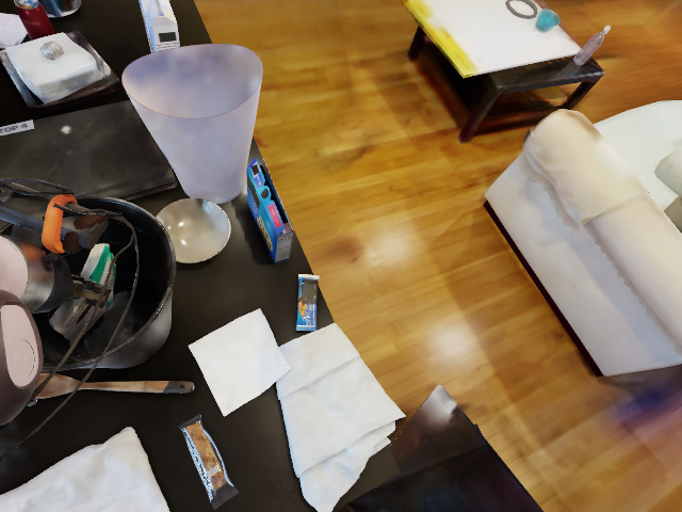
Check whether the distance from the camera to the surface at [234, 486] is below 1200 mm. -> Yep.
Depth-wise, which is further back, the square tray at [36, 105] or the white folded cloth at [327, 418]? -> The square tray.
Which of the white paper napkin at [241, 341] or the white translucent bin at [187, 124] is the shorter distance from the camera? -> The white translucent bin.
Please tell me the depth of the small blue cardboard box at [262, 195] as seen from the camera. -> 846 mm.
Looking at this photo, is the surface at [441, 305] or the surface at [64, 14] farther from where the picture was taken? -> The surface at [441, 305].
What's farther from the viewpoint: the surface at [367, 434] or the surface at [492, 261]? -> The surface at [492, 261].
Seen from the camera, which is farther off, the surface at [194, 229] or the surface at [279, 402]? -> The surface at [194, 229].
